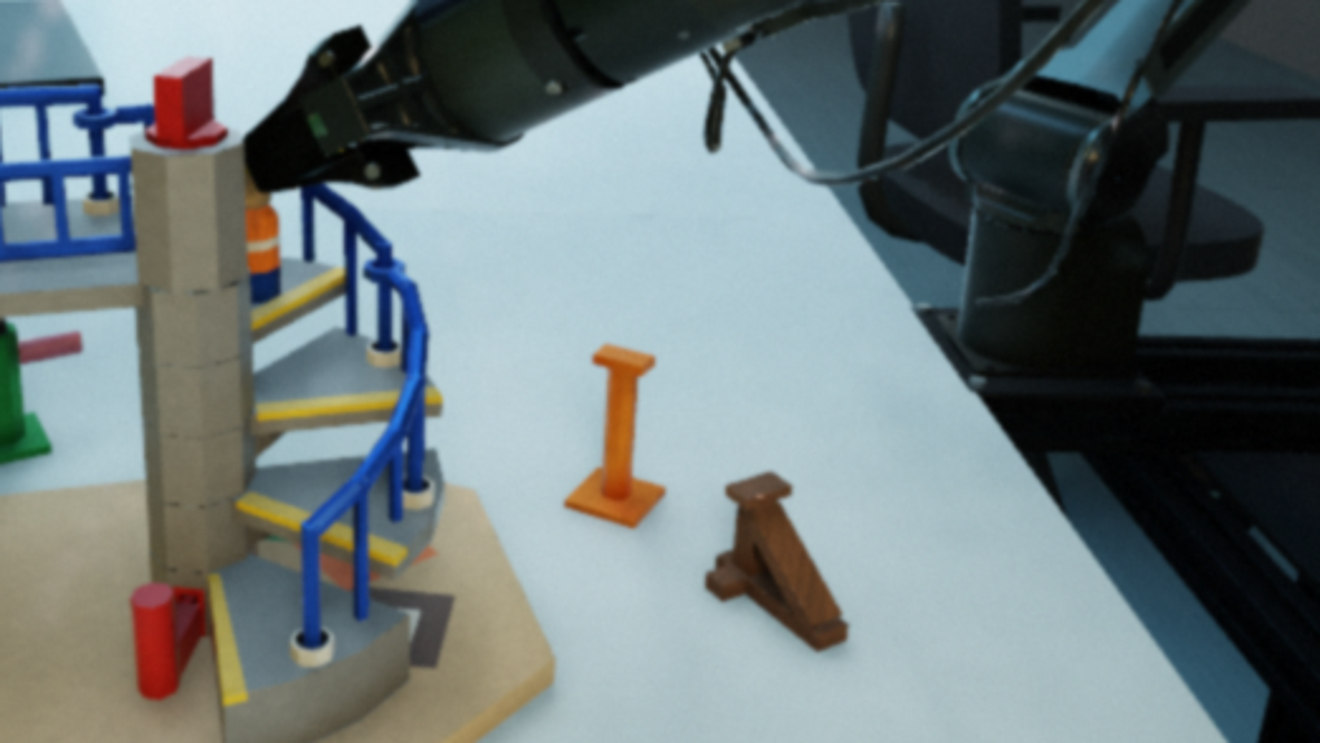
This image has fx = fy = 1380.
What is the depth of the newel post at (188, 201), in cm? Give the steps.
Physical span ≈ 5.2 cm
Endpoints: (187, 149), (191, 292)
Apparent span = √((191 - 187)² + (292 - 149)²) = 143 px
Distance = focal length · physical span / apparent span = 1380 · 5.2 / 143 = 50.2 cm
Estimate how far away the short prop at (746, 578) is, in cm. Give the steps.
Physical span ≈ 4.5 cm
Endpoints: (711, 593), (809, 554)
Apparent span = √((809 - 711)² + (593 - 554)²) = 105 px
Distance = focal length · physical span / apparent span = 1380 · 4.5 / 105 = 59.1 cm
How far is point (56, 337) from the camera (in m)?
0.676
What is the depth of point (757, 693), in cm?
52.2
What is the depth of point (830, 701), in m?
0.519
